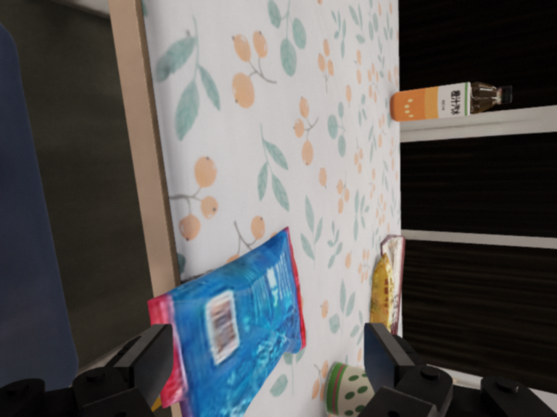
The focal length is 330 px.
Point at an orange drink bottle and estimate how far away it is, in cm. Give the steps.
Position in the image: (428, 97)
Endpoints: (441, 86), (445, 117)
Apparent size = √((445 − 441)² + (117 − 86)²) = 31 px
True size ≈ 6.3 cm
Depth = focal length × true size / apparent size = 330 × 6.3 / 31 = 67.1 cm
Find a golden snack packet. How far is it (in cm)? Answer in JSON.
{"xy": [384, 298], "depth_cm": 60.5}
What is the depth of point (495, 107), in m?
0.889
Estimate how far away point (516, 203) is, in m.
1.097
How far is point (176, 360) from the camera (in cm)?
19.0
